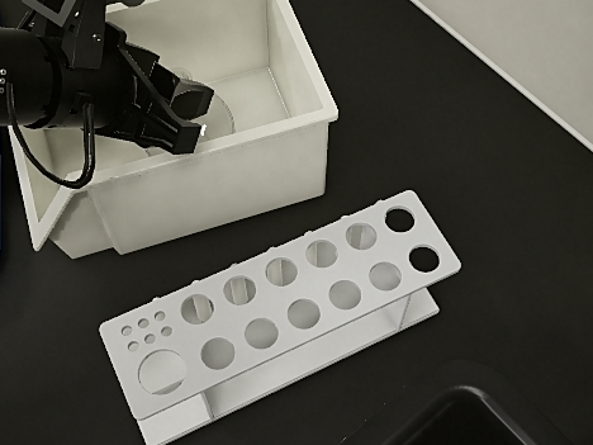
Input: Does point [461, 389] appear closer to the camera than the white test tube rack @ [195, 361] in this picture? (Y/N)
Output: N
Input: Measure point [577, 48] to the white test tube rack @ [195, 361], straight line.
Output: About 0.399 m
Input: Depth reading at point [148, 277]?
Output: About 0.629 m
